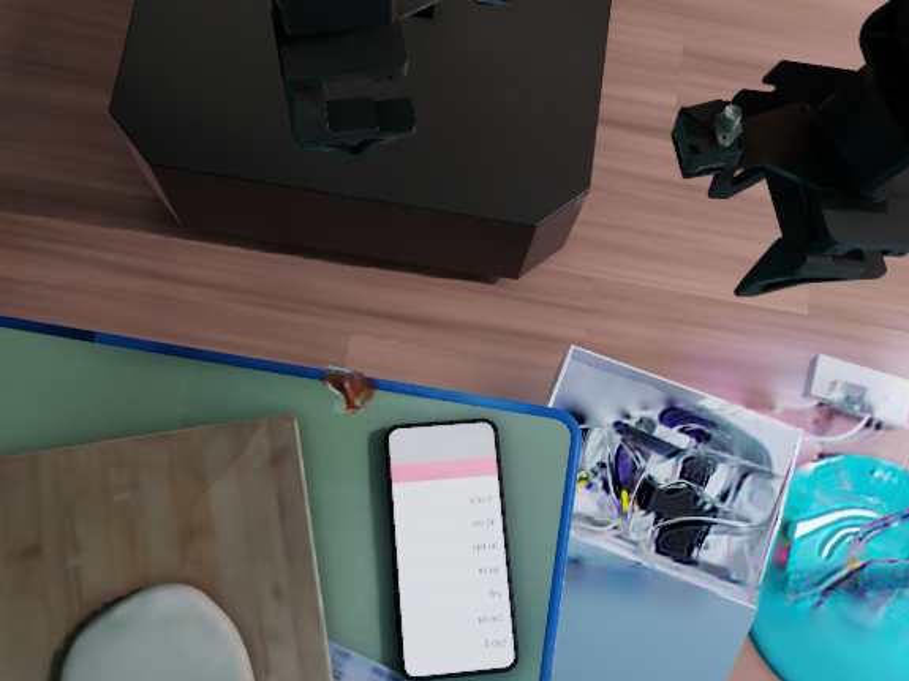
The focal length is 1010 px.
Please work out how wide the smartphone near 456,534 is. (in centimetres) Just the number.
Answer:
7.5
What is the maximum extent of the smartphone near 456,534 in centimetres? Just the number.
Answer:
16.3
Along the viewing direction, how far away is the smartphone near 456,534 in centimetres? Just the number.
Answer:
65.0
